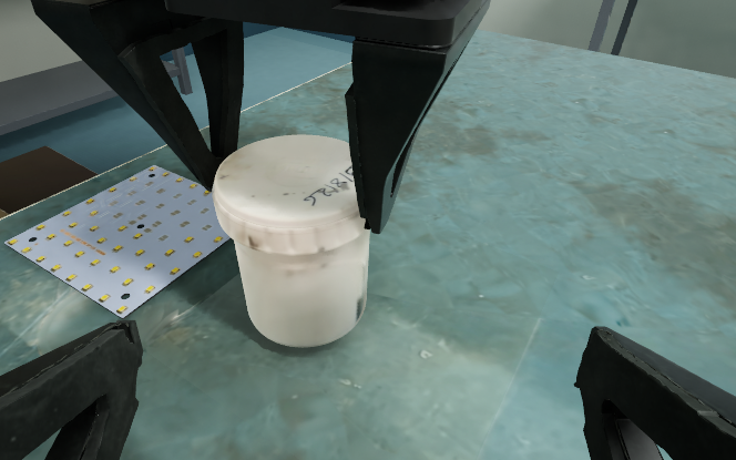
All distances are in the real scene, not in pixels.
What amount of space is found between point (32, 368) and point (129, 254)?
19.2 cm

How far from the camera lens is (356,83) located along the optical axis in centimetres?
10.6

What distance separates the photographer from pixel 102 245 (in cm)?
25.4

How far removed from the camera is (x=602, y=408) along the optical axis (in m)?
0.086

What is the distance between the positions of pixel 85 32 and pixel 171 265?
0.142 m

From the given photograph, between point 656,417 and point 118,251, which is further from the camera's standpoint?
point 118,251

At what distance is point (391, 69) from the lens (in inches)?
3.92

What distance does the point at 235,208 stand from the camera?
154mm

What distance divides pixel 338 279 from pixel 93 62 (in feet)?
0.346

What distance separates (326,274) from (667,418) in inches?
4.73

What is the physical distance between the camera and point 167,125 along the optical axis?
0.488 feet

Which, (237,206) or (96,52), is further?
(237,206)

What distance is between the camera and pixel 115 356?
3.43 inches

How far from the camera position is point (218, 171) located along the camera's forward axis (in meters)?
0.170

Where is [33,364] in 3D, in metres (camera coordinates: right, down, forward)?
(-0.053, 0.021, 0.075)

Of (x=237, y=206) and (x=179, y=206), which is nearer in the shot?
(x=237, y=206)

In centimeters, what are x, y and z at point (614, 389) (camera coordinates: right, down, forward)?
(4.3, 2.8, 8.1)
